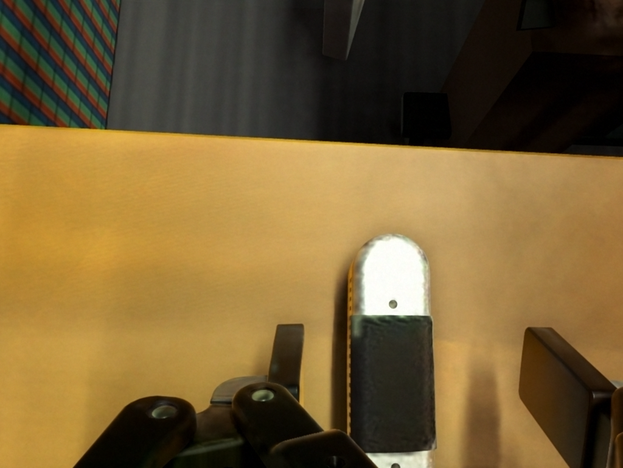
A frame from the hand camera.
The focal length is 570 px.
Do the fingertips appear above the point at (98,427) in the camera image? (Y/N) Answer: Y
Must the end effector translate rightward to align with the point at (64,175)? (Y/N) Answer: N
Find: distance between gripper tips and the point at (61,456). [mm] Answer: 113 mm
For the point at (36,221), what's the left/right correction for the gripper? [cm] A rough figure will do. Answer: 12 cm left
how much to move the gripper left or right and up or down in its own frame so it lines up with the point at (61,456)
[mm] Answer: 106 mm left, 39 mm down
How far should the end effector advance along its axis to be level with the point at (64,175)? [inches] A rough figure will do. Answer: 2 in
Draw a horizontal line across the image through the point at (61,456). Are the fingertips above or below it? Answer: above
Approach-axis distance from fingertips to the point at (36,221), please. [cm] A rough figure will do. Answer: 4 cm
